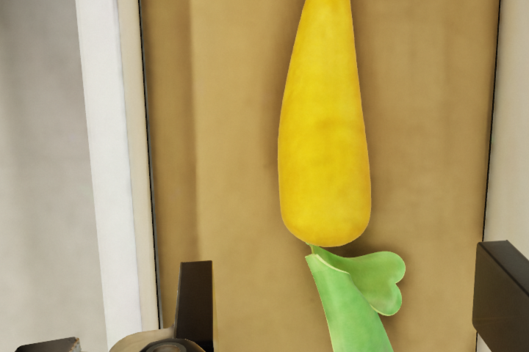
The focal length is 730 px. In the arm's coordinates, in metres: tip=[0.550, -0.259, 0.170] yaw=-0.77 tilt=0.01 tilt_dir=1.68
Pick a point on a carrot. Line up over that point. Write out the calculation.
Carrot: at (344, 286)
Going straight down, the gripper lands at: (292, 154)
Error right in the image ≈ 0.018 m
Error up in the image ≈ -0.053 m
Image right, in the arm's axes = (cos(yaw), sin(yaw)) = (cos(-0.77), sin(-0.77)) = (0.718, -0.696)
Image up, in the arm's axes = (-sin(yaw), cos(yaw)) = (0.696, 0.718)
Move = error right × image right + error up × image up = 0.018 × (0.718, -0.696) + (-0.053) × (0.696, 0.718) = (-0.024, -0.051) m
New position = tip + move = (0.550, -0.259) + (-0.024, -0.051) = (0.526, -0.310) m
Length of the move = √((-0.024)² + (-0.051)²) = 0.056 m
Lined up to begin with (within 0.02 m)? 0.056 ≥ 0.02, so no
